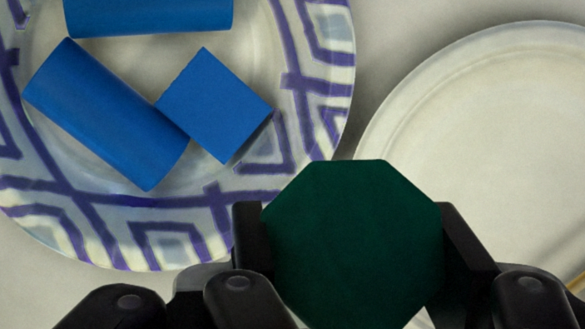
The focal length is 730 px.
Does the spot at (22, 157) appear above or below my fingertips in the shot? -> The spot at (22, 157) appears above the fingertips in the shot.
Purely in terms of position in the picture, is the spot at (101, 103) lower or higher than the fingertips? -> In the picture, the spot at (101, 103) appears higher than the fingertips.
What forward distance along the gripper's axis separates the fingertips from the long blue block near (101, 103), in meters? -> Roughly 0.106 meters ahead of the tips.
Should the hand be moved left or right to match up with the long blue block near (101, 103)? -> Left, that's it.
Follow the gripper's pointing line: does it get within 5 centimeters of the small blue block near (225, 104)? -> yes
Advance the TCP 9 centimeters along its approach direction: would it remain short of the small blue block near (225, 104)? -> yes
